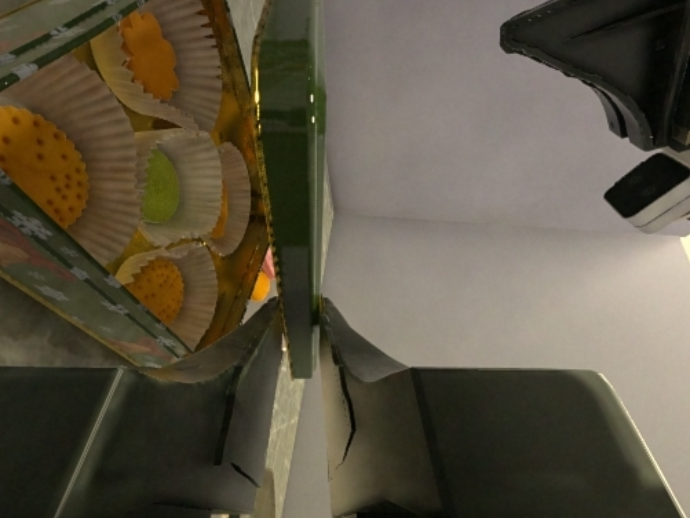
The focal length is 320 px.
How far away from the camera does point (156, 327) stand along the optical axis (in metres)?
0.138

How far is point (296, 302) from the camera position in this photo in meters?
0.114

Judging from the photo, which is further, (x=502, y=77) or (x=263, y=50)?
(x=502, y=77)

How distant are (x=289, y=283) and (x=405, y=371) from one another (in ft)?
0.251

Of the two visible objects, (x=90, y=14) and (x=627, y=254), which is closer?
(x=90, y=14)

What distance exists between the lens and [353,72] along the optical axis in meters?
0.594

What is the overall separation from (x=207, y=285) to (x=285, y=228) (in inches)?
6.88

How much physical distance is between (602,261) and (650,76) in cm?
74.6

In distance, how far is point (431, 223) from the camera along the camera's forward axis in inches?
35.05

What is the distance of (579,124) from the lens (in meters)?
0.633

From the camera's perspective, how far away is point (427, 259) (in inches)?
32.76

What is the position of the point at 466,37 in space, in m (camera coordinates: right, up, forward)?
(0.178, 0.329, 0.534)

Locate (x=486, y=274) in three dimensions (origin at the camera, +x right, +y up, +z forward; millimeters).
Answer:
(339, -49, 806)

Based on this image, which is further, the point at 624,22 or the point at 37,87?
the point at 624,22

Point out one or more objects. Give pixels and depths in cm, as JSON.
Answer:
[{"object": "tin lid", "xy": [287, 152], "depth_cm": 7.2}]

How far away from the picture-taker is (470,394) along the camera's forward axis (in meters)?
0.030

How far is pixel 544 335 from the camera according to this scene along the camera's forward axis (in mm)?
723

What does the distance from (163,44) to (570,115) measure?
0.669 meters
